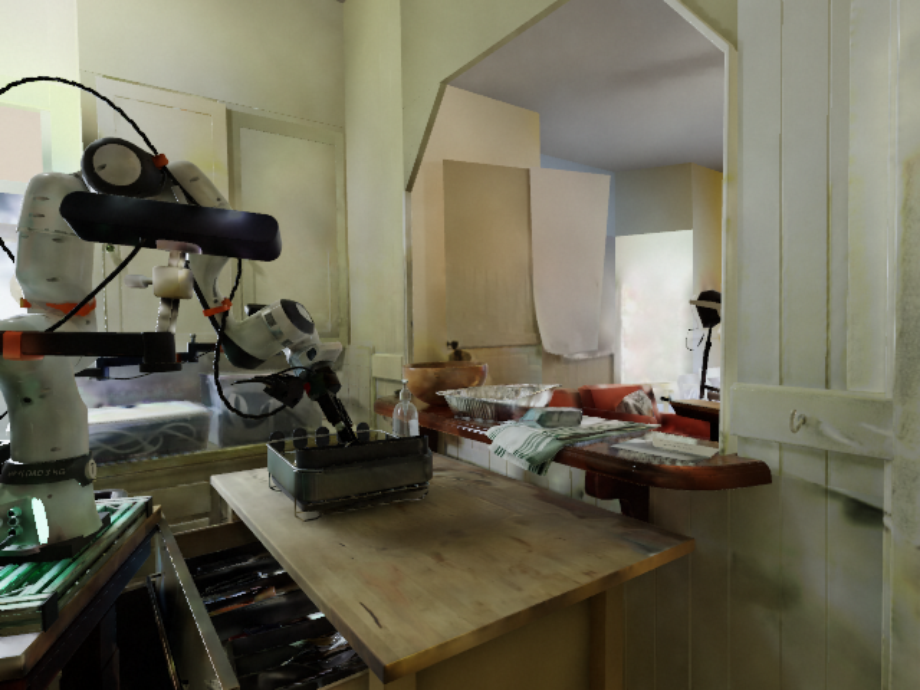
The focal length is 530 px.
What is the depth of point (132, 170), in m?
0.899
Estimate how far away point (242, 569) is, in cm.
124.7
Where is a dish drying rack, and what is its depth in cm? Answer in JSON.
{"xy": [318, 489], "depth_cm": 109.2}
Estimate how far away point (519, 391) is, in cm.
160.4
